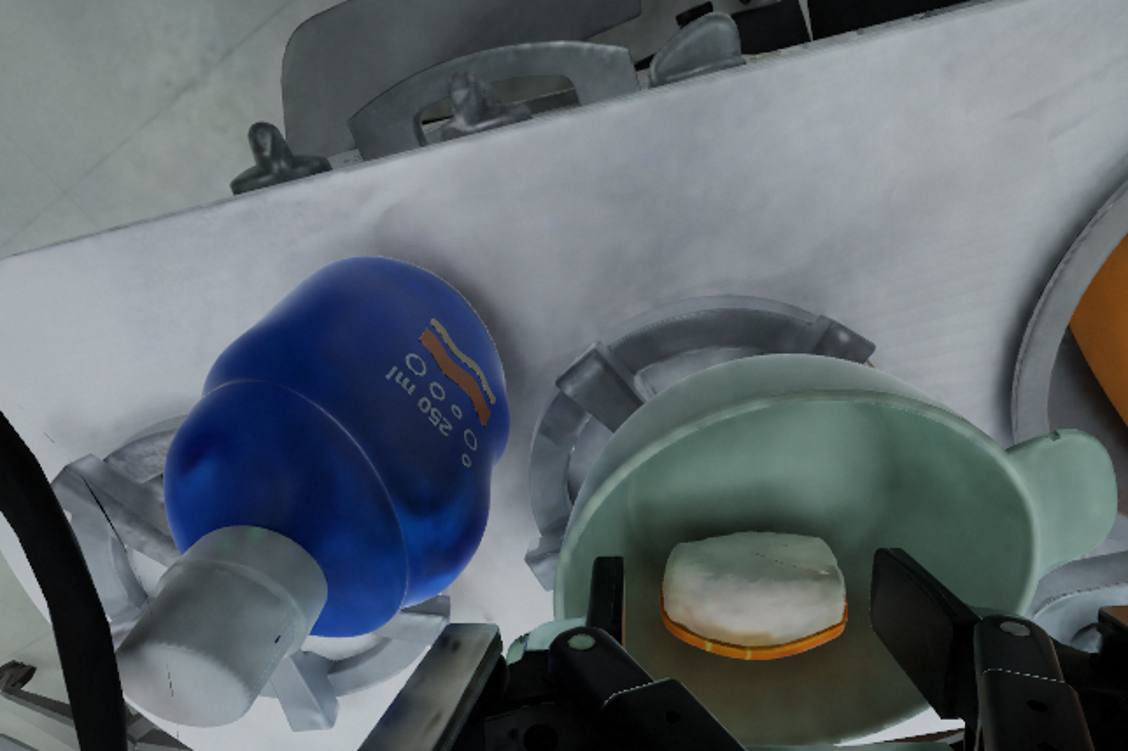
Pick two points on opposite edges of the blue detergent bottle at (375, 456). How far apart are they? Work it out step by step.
True size ≈ 6.8 cm
Edges: (216, 358), (486, 525)
Apparent size = sqrt((486 - 216)^2 + (525 - 358)^2) = 317 px
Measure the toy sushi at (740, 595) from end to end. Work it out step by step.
True size ≈ 5.3 cm
Edges: (660, 595), (845, 595)
Apparent size = 845 - 660 = 185 px
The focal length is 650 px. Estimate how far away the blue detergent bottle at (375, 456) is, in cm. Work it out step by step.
Distance = focal length * true size / apparent size = 650 * 6.8 / 317 = 13.9 cm
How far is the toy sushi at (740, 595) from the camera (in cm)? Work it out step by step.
Distance = focal length * true size / apparent size = 650 * 5.3 / 185 = 18.6 cm
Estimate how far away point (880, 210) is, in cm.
19.3
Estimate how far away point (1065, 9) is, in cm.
16.9
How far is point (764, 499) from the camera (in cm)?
20.2
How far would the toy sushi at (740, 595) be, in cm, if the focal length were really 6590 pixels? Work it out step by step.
Distance = focal length * true size / apparent size = 6590 * 5.3 / 185 = 188.8 cm
